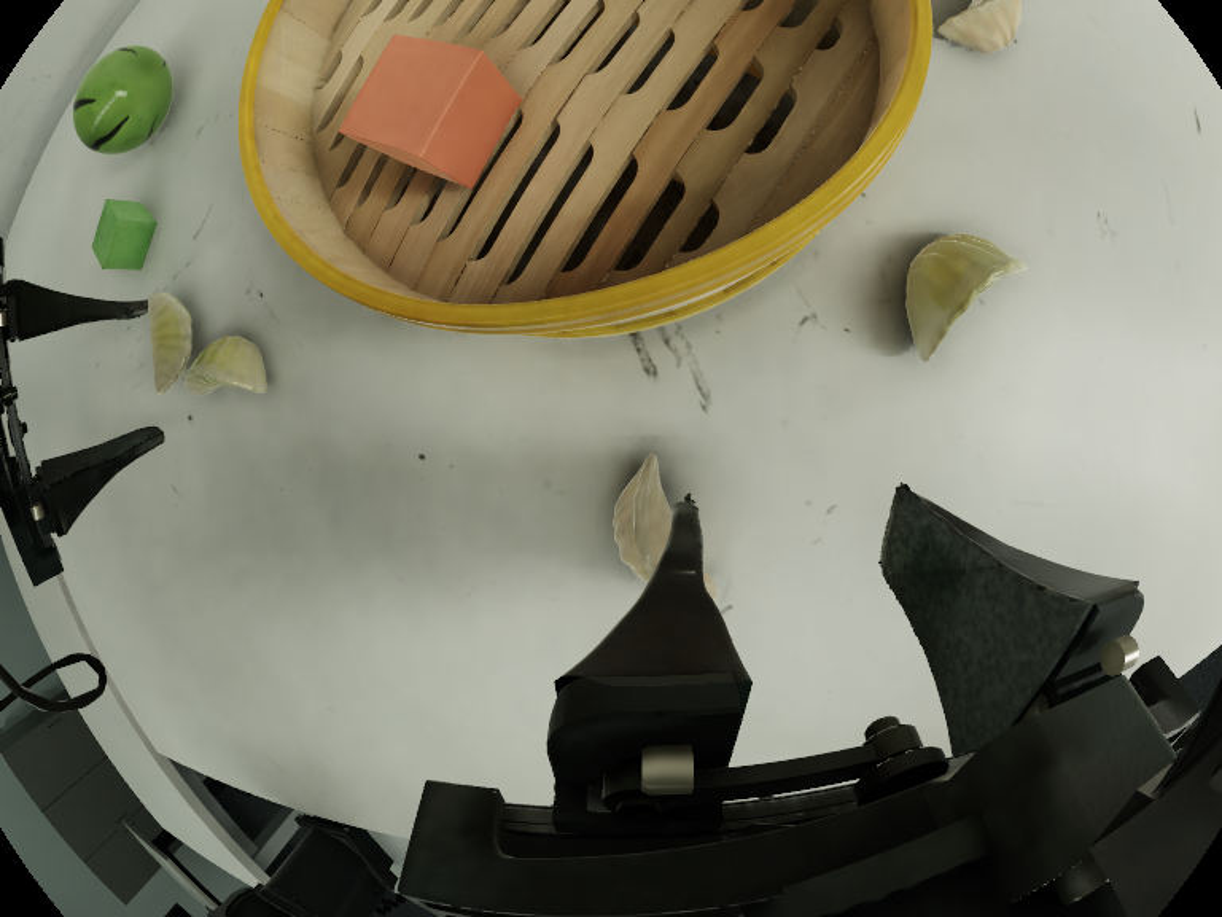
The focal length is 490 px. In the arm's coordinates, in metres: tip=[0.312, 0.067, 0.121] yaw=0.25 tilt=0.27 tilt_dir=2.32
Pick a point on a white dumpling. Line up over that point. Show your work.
White dumpling: at (969, 32)
Going straight down, the gripper lands at: (768, 471)
Offset right in the image ≈ 0.092 m
Offset up in the image ≈ 0.179 m
Image right, in the arm's axes = (cos(yaw), sin(yaw)) = (cos(0.25), sin(0.25)) = (0.969, 0.247)
Image up, in the arm's axes = (-sin(yaw), cos(yaw)) = (-0.247, 0.969)
Move = offset right * image right + offset up * image up = 0.092 * (0.969, 0.247) + 0.179 * (-0.247, 0.969) = (0.045, 0.196) m
New position = tip + move = (0.312, 0.067) + (0.045, 0.196) = (0.357, 0.263) m
Distance to move = sqrt(0.045^2 + 0.196^2) = 0.201 m
Lined up before the move (within 0.02 m)? 0.201 >= 0.02, so no
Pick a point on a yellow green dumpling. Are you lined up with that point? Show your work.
Yellow green dumpling: at (953, 261)
Going straight down, the gripper lands at: (768, 471)
Offset right in the image ≈ 0.060 m
Offset up in the image ≈ 0.076 m
Image right, in the arm's axes = (cos(yaw), sin(yaw)) = (cos(0.25), sin(0.25)) = (0.969, 0.247)
Image up, in the arm's axes = (-sin(yaw), cos(yaw)) = (-0.247, 0.969)
Move = offset right * image right + offset up * image up = 0.060 * (0.969, 0.247) + 0.076 * (-0.247, 0.969) = (0.039, 0.088) m
New position = tip + move = (0.312, 0.067) + (0.039, 0.088) = (0.351, 0.155) m
Distance to move = sqrt(0.039^2 + 0.088^2) = 0.096 m
Lined up (within 0.02 m)? 0.096 >= 0.02, so no
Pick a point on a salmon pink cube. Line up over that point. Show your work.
Salmon pink cube: at (427, 97)
Going straight down, the gripper lands at: (768, 471)
Offset right in the image ≈ -0.093 m
Offset up in the image ≈ 0.119 m
Image right, in the arm's axes = (cos(yaw), sin(yaw)) = (cos(0.25), sin(0.25)) = (0.969, 0.247)
Image up, in the arm's axes = (-sin(yaw), cos(yaw)) = (-0.247, 0.969)
Move = offset right * image right + offset up * image up = -0.093 * (0.969, 0.247) + 0.119 * (-0.247, 0.969) = (-0.120, 0.092) m
New position = tip + move = (0.312, 0.067) + (-0.120, 0.092) = (0.192, 0.159) m
Distance to move = sqrt((-0.120)^2 + 0.092^2) = 0.151 m
Lined up before the move (within 0.02 m)? 0.151 >= 0.02, so no
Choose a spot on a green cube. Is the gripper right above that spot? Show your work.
Green cube: at (123, 230)
Going straight down, the gripper lands at: (768, 471)
Offset right in the image ≈ -0.351 m
Offset up in the image ≈ 0.154 m
Image right, in the arm's axes = (cos(yaw), sin(yaw)) = (cos(0.25), sin(0.25)) = (0.969, 0.247)
Image up, in the arm's axes = (-sin(yaw), cos(yaw)) = (-0.247, 0.969)
Move = offset right * image right + offset up * image up = -0.351 * (0.969, 0.247) + 0.154 * (-0.247, 0.969) = (-0.378, 0.063) m
New position = tip + move = (0.312, 0.067) + (-0.378, 0.063) = (-0.066, 0.130) m
Distance to move = sqrt((-0.378)^2 + 0.063^2) = 0.383 m
Lined up (within 0.02 m)? 0.383 >= 0.02, so no
